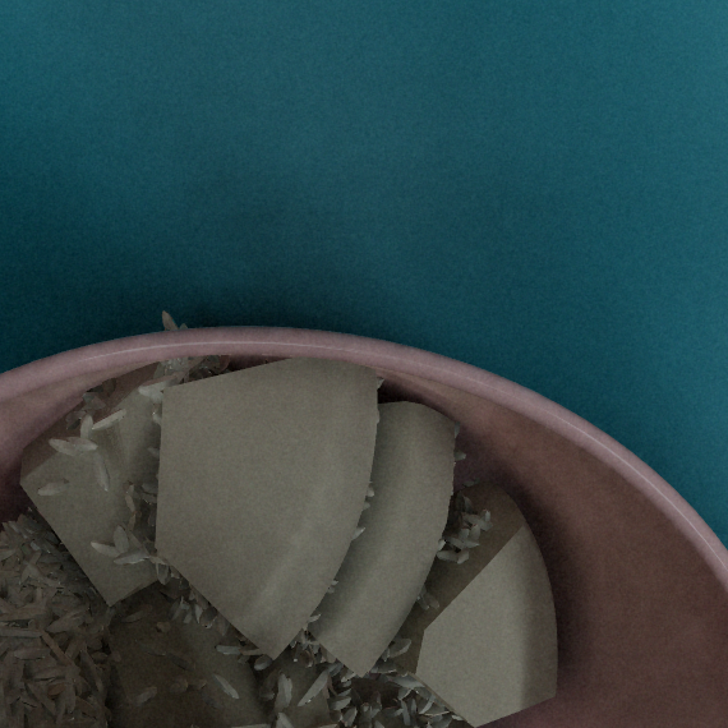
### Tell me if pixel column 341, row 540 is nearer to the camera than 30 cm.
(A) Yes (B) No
(A)

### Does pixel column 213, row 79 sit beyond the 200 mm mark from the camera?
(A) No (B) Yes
(A)

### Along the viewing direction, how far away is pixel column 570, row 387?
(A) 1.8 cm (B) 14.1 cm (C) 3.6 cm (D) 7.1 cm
(B)

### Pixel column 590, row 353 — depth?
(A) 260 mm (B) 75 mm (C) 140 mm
(C)

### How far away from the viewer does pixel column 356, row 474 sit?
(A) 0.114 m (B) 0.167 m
(A)

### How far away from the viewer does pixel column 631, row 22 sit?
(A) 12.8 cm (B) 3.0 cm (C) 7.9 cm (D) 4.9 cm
(A)

